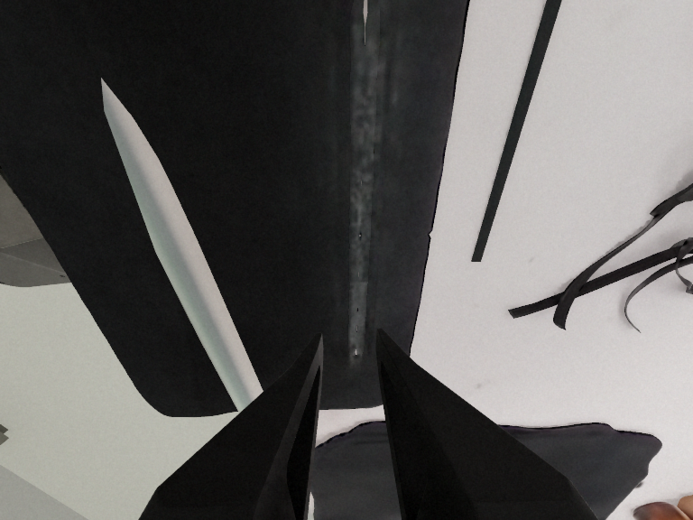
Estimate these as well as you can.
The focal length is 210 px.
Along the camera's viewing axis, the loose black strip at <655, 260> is 16.8 cm out.
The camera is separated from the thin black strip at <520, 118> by 13.8 cm.
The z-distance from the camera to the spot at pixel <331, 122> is 13.7 cm.
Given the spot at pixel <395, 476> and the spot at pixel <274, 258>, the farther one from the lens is the spot at pixel <274, 258>.
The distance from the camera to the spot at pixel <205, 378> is 22.8 cm.
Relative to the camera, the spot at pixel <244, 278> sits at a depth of 18.3 cm.
